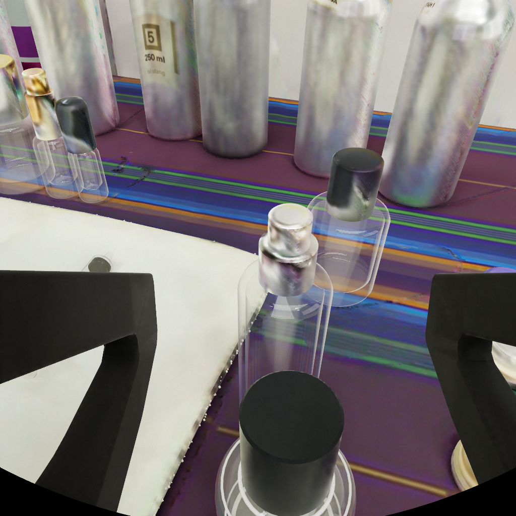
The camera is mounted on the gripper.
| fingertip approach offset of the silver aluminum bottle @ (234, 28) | 26.2 cm |
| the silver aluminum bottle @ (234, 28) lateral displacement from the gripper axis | left by 2.2 cm |
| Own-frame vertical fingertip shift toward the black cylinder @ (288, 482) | down |
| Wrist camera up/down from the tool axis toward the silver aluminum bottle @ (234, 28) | up |
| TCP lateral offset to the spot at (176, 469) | left by 3.8 cm |
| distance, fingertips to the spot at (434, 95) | 23.3 cm |
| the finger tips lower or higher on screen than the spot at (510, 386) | higher |
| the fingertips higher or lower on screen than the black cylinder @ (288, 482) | higher |
